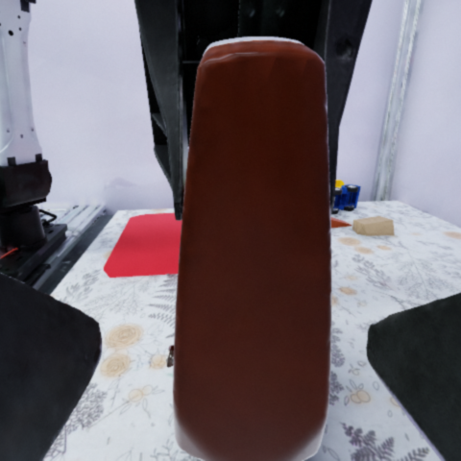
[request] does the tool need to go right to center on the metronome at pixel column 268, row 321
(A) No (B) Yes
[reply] (B) Yes
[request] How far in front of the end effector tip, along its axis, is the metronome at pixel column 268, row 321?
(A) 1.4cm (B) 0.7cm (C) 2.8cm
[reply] (C) 2.8cm
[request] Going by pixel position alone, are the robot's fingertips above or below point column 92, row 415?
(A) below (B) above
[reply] (B) above
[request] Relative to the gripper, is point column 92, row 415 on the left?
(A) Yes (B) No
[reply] (A) Yes
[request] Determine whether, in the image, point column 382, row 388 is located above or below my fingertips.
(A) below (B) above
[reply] (A) below
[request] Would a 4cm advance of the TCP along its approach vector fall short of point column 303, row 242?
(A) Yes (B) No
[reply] (B) No
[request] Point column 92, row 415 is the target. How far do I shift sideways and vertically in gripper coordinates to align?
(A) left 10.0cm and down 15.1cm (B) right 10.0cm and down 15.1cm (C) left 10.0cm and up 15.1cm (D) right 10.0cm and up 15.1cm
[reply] (A) left 10.0cm and down 15.1cm
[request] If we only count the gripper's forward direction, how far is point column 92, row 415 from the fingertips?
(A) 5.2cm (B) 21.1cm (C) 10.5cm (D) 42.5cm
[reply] (C) 10.5cm
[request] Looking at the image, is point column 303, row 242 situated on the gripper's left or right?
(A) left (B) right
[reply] (B) right
